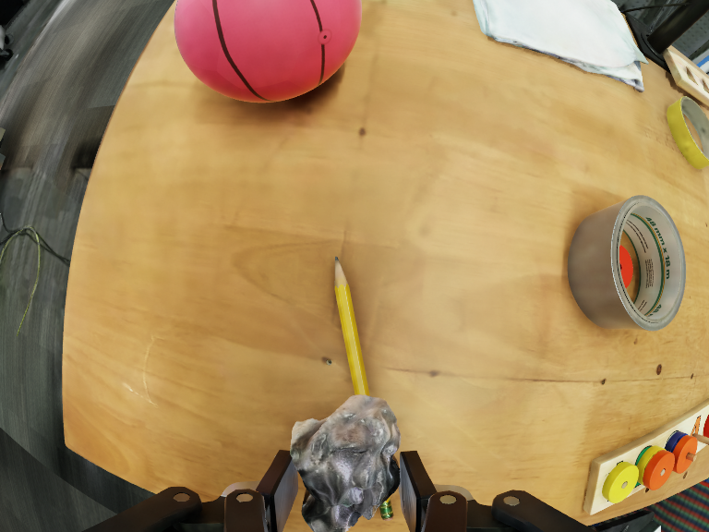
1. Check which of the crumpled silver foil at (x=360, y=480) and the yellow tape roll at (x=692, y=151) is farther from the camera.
Farther: the yellow tape roll
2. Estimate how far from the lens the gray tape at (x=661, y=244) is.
17.0 cm, roughly.
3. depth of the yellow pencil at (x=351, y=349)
18.9 cm or so.
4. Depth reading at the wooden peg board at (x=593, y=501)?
The wooden peg board at (x=593, y=501) sits about 16.6 cm away.
